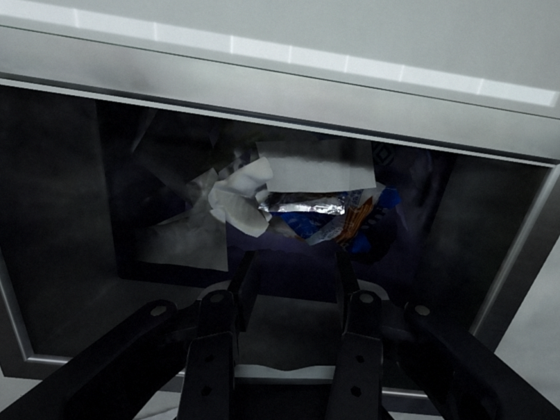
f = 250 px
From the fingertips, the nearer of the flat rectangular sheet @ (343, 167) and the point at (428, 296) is the point at (428, 296).
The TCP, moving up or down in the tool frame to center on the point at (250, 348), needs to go 3 inches down.
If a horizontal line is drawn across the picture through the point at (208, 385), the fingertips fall above it.
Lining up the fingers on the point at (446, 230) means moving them 4 inches right and 0 inches up.
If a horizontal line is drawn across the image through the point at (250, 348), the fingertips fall above it.
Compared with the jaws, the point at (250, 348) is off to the left.
